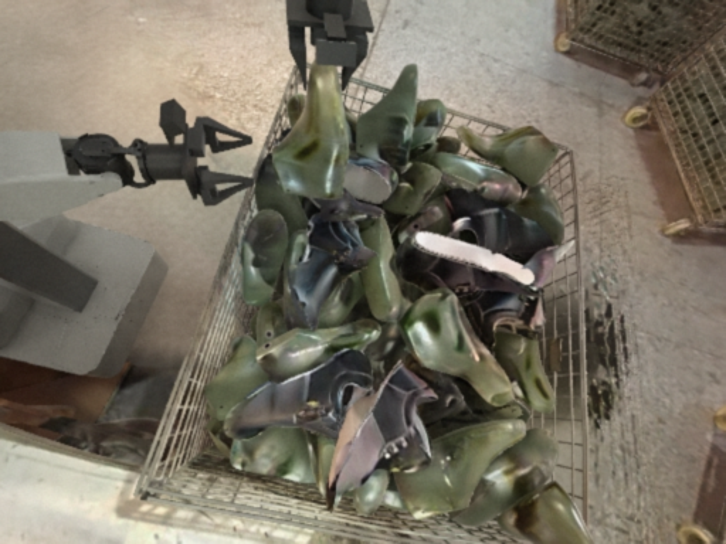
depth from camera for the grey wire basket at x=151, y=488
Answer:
551 mm
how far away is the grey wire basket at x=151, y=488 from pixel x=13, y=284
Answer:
753 mm
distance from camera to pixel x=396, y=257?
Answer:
819 mm
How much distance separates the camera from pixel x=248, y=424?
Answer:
762 mm
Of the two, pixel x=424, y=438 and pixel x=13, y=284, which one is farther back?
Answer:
Pixel x=13, y=284
